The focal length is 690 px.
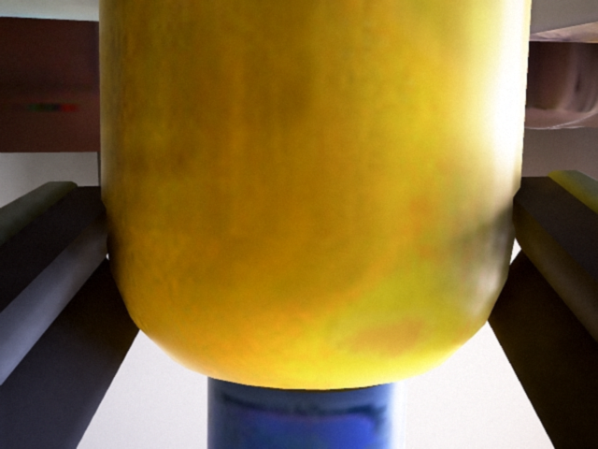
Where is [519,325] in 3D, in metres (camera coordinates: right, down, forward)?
(0.028, 0.013, 0.088)

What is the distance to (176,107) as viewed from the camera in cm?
7.3

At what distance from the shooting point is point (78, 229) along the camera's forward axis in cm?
7.8

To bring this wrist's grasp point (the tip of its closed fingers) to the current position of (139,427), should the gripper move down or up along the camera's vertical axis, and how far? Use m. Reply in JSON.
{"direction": "down", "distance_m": 0.520}

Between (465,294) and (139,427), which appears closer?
(465,294)

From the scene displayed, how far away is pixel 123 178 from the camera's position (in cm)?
8.0

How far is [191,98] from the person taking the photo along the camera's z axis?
7.2 centimetres

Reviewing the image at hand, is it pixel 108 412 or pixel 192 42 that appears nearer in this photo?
pixel 192 42

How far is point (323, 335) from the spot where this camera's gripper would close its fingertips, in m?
0.029

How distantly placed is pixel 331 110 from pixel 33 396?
42 millimetres

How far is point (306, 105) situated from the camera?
69mm

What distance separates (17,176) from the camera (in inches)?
62.58

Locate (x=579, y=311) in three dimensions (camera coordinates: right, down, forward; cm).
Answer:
(2.9, 0.9, 7.1)

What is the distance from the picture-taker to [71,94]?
38.12 inches

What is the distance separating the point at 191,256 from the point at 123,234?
0.012 meters

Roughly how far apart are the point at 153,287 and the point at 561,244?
0.044m

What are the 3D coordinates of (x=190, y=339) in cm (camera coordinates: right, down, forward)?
(-1.3, 1.3, 7.9)

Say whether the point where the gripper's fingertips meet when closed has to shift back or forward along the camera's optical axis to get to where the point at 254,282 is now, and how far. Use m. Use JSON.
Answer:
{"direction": "back", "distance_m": 0.030}

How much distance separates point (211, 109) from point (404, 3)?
0.022 meters

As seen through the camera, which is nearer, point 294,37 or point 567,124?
point 294,37

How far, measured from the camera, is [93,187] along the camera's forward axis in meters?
0.096

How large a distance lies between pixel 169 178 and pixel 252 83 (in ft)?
0.046

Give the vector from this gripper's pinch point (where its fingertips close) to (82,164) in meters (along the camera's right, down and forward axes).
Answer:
(-0.516, -0.146, 1.529)

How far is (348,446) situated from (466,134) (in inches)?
1.70

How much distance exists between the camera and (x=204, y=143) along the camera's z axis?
0.235ft
